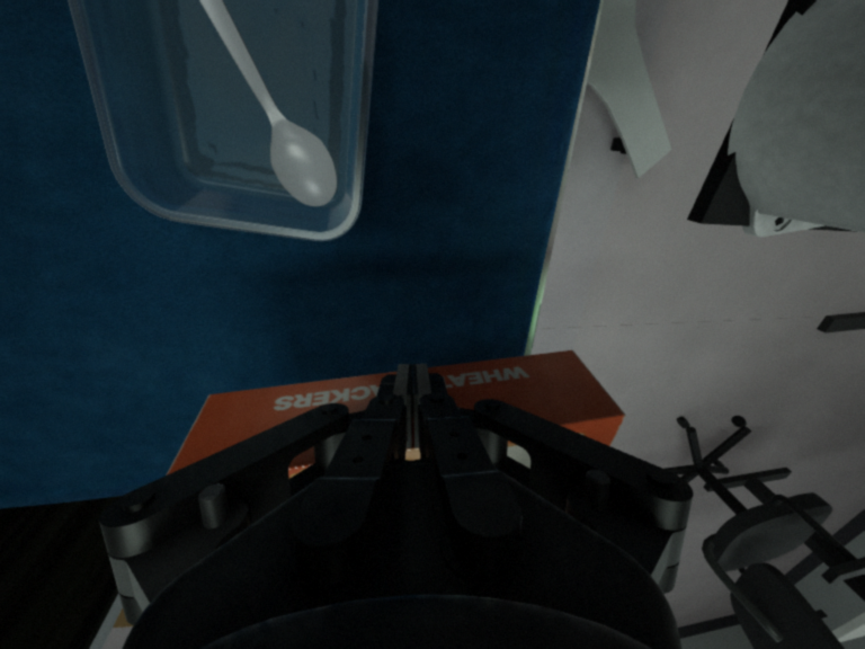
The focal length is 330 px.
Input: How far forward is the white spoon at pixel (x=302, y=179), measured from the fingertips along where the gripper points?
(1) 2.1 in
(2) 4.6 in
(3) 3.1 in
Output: 3
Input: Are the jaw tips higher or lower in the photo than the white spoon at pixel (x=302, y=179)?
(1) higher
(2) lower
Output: 2
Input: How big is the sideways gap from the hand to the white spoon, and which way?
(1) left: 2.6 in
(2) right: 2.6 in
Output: 1
